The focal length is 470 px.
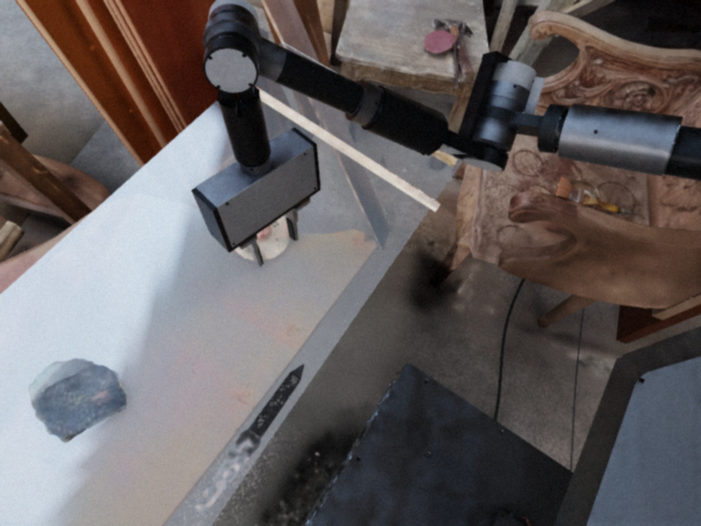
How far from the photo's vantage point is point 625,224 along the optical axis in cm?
98.6

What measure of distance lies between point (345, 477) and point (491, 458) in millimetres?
340

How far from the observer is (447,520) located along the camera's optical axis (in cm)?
101.9

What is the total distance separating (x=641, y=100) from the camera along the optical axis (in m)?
1.353

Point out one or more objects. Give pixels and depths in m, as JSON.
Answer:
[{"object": "dark pointed knife", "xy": [245, 449], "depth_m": 0.583}, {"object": "long pale wooden strip", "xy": [273, 103], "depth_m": 0.808}, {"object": "yellow handled paint brush", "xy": [566, 194], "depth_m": 1.250}, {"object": "pink sanding disc", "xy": [438, 38], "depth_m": 1.447}]

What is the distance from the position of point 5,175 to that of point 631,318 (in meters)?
2.113

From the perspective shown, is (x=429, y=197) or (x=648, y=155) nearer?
(x=648, y=155)

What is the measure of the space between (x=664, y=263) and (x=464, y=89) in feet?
2.595

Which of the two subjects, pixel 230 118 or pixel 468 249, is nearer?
pixel 230 118

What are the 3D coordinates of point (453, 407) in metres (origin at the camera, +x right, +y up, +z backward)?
(0.244, -0.344, -1.121)

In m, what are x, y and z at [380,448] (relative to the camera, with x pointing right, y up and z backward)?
(0.067, -0.418, -1.061)

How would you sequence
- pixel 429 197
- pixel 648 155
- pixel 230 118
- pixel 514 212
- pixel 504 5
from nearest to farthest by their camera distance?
1. pixel 230 118
2. pixel 648 155
3. pixel 429 197
4. pixel 514 212
5. pixel 504 5

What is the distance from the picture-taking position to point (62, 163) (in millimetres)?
1551

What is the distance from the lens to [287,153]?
0.568 m

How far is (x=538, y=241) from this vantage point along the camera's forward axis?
1.260 metres

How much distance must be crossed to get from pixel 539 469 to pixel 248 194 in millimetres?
954

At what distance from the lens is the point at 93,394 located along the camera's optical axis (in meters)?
0.581

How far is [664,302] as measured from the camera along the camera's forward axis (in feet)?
3.834
